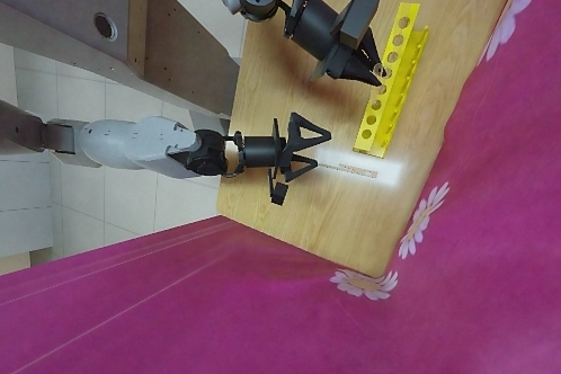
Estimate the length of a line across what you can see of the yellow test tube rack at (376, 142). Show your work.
Real size ≈ 31.6 cm
Edges: (367, 154), (412, 30)
Size in pixels = √((412 − 367)² + (154 − 30)²) = 132 px
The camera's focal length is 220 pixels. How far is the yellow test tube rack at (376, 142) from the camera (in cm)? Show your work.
Distance = focal length × real size / size in pixels = 220 × 31.6 / 132 = 52.7 cm
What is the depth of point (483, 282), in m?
0.229
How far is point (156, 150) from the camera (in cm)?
37.2
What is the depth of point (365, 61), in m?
0.348
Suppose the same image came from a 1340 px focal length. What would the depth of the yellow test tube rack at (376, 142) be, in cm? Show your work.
Distance = focal length × real size / size in pixels = 1340 × 31.6 / 132 = 320.8 cm
